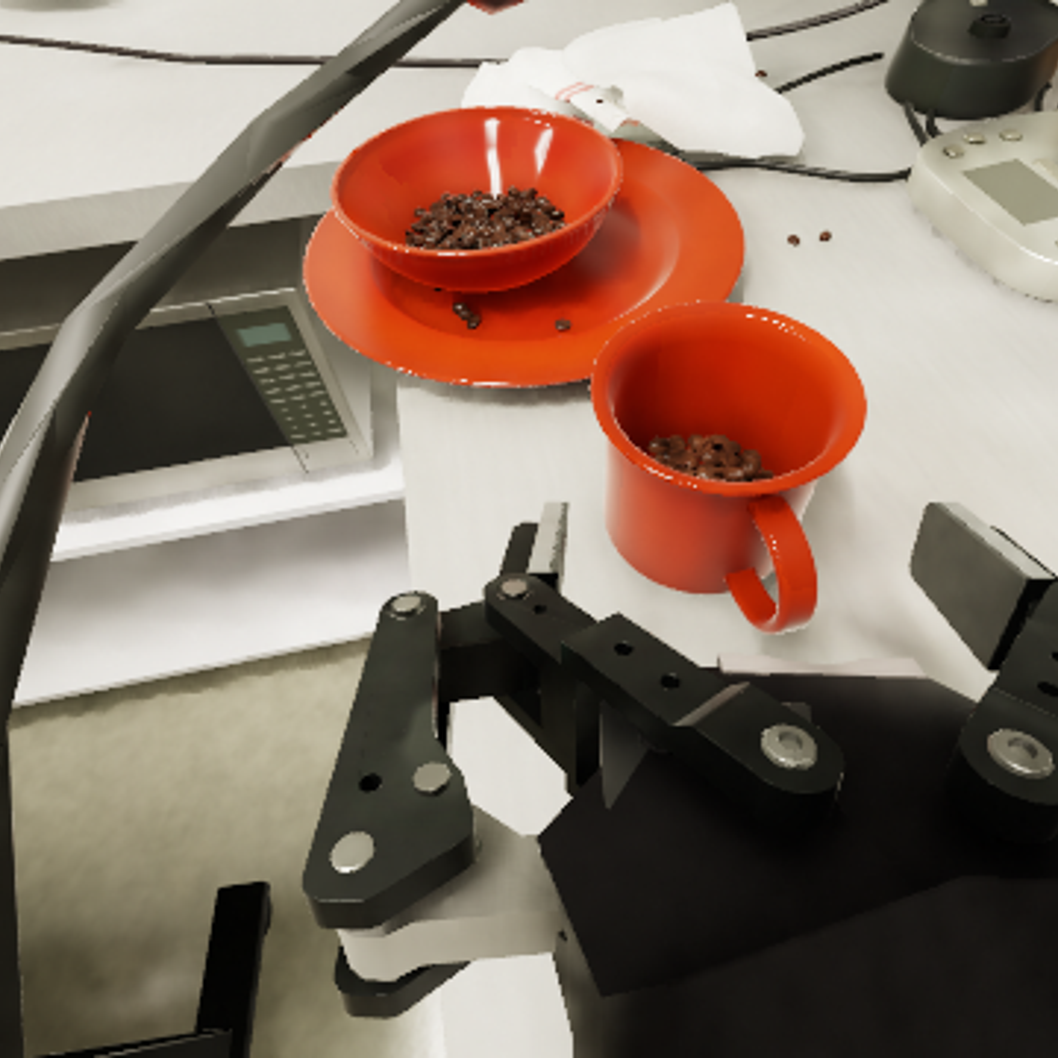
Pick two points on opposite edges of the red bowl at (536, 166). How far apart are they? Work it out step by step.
Real size ~ 15.2 cm
Edges: (332, 198), (614, 198)
Size in pixels = 614 - 332 = 282 px
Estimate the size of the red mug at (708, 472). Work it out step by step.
Real size ~ 11.0 cm
Edges: (677, 590), (753, 306)
Size in pixels = sqrt((753 - 677)**2 + (590 - 306)**2) = 294 px
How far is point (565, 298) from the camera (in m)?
0.360
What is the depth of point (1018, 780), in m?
0.068
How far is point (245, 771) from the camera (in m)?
1.121
